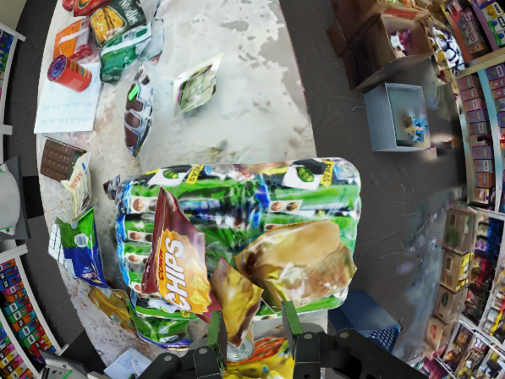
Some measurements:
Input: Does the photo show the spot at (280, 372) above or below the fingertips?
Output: Below.
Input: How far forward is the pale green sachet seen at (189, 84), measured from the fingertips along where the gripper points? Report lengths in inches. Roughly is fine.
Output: 7 inches.
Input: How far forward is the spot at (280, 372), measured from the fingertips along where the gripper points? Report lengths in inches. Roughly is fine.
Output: 7 inches.
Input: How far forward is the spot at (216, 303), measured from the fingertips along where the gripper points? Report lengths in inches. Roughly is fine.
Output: 3 inches.
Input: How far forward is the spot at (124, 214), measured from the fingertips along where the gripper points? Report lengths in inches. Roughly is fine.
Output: 5 inches.
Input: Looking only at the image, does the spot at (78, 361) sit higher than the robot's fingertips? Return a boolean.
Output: False.
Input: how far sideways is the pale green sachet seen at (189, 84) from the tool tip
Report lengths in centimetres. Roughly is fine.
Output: Left 9 centimetres.
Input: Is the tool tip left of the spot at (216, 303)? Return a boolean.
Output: False
